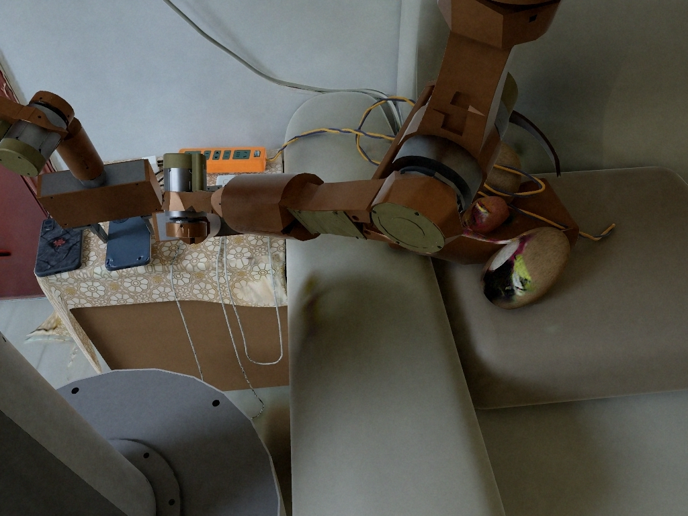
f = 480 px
shallower of the orange power strip near (255, 164) and the black phone near (60, 244) ... the black phone
the point at (385, 480) depth from viewpoint ... 0.47 meters
depth to the point at (589, 5) ... 0.74 meters
